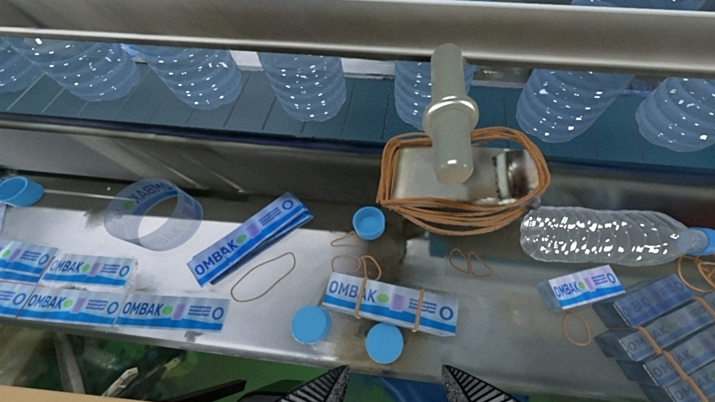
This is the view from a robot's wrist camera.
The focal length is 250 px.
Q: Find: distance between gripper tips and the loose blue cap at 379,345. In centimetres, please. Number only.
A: 4.7
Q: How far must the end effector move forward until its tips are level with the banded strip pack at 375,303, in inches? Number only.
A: 1.8
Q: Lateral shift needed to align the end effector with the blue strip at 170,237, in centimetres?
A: left: 22.9
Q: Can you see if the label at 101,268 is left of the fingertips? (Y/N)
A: Y
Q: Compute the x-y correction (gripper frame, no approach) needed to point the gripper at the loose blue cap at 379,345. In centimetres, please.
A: left: 1.2 / down: 1.2
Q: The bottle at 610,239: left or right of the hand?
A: right
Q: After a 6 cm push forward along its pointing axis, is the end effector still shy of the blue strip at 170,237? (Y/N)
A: Y
